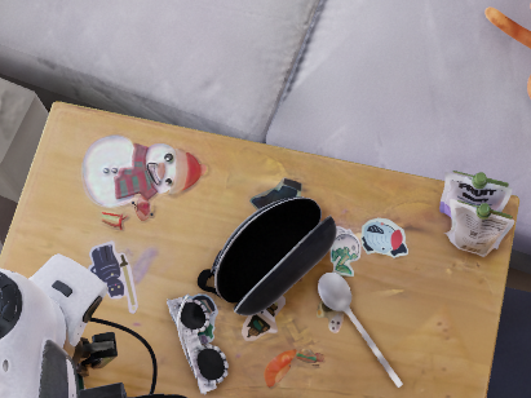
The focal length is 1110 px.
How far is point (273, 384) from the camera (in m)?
1.31
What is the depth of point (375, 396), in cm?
131.2
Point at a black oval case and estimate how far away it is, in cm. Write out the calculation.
Position in the image: (269, 234)
Opposite edges: (223, 299), (318, 204)
Apparent size = sqrt((318 - 223)**2 + (299 - 204)**2) = 134 px
True size ~ 16.2 cm
Distance = focal length * true size / apparent size = 1110 * 16.2 / 134 = 134.2 cm
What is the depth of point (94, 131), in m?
1.41
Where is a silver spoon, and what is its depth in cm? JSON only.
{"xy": [340, 299], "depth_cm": 135.0}
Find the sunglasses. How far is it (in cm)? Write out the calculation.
Position in the image: (207, 357)
Opposite edges: (183, 299), (216, 383)
Apparent size = sqrt((216 - 183)**2 + (383 - 299)**2) = 90 px
True size ~ 10.5 cm
Distance = focal length * true size / apparent size = 1110 * 10.5 / 90 = 129.5 cm
